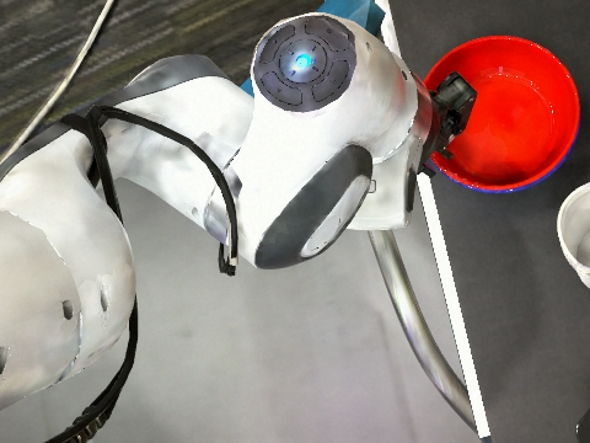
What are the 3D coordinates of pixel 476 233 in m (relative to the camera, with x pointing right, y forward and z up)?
(0.159, 1.466, -0.010)

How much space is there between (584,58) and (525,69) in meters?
0.057

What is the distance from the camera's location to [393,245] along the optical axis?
156.5 centimetres

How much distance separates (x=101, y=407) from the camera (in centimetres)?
95.5

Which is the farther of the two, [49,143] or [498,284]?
[498,284]

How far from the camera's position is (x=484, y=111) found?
148.5cm

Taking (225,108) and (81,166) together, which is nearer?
(81,166)

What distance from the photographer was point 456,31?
4.997 feet

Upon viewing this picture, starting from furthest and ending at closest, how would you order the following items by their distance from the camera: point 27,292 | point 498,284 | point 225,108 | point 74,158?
point 498,284
point 225,108
point 74,158
point 27,292

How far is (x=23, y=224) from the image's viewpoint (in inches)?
37.17

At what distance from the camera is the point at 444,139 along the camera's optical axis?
1.360 metres

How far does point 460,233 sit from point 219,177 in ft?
1.300

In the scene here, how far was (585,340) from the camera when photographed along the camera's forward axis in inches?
56.03

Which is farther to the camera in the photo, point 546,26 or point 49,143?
point 546,26

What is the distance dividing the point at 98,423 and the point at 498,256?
1.826 ft

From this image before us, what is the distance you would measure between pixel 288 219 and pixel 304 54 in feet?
0.366

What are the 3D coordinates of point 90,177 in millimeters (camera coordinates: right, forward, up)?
(-134, 1100, 29)

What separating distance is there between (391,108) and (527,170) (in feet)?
1.128

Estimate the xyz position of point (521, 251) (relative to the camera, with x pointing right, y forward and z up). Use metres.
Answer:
(0.197, 1.455, -0.026)

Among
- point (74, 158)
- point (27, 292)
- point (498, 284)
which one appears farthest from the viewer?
point (498, 284)

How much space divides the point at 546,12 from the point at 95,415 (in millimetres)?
722

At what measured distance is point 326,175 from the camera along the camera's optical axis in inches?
44.39

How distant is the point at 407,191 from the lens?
122.0 centimetres
